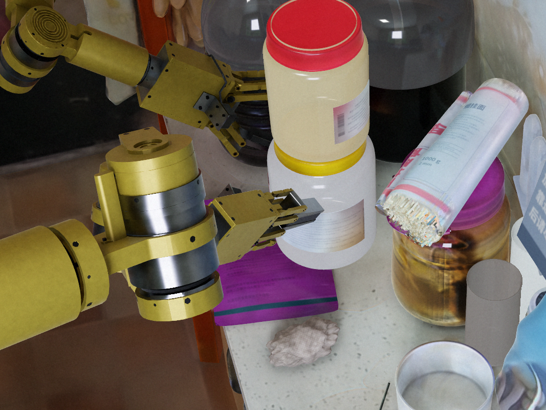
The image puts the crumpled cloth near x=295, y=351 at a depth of 188 cm.
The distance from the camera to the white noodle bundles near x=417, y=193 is 173 cm.
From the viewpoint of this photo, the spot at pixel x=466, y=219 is 179 cm away.
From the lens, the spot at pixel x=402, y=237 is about 185 cm away.
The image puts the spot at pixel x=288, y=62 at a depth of 173 cm.
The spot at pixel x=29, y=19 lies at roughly 176 cm from the camera.
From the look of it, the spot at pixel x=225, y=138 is 193 cm from the camera.
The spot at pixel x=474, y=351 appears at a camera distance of 183 cm.
